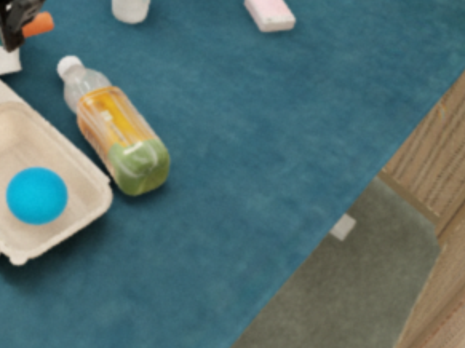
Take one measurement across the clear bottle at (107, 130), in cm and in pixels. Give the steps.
Physical size ≈ 6.7 cm
Edges: (89, 143), (137, 111)
Size in pixels = sqrt((137 - 89)^2 + (143 - 111)^2) = 58 px
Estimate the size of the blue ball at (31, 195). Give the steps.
Physical size ≈ 6.1 cm
Edges: (4, 195), (68, 195)
Size in pixels = 68 - 4 = 64 px
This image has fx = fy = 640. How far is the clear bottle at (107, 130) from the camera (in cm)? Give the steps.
Distance = focal length * physical size / size in pixels = 640 * 6.7 / 58 = 73.9 cm
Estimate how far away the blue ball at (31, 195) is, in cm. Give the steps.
Distance = focal length * physical size / size in pixels = 640 * 6.1 / 64 = 61.0 cm
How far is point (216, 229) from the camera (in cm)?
71.2
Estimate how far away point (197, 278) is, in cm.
66.6
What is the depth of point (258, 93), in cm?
87.5
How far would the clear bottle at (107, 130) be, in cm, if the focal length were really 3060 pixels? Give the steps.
Distance = focal length * physical size / size in pixels = 3060 * 6.7 / 58 = 353.5 cm
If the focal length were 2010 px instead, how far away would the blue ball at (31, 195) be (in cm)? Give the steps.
Distance = focal length * physical size / size in pixels = 2010 * 6.1 / 64 = 191.6 cm
